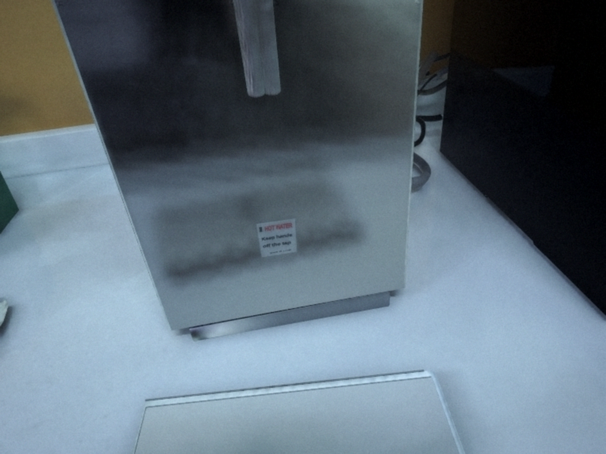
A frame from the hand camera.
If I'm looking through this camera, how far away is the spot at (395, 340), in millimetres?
roughly 333 millimetres
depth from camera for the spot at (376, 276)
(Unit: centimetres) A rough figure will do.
roughly 34 centimetres
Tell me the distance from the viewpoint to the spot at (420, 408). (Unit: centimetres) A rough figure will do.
roughly 26 centimetres
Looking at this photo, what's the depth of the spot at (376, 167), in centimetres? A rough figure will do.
roughly 29 centimetres
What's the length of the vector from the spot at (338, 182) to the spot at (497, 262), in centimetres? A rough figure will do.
roughly 19 centimetres
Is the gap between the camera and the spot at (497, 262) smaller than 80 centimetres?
yes
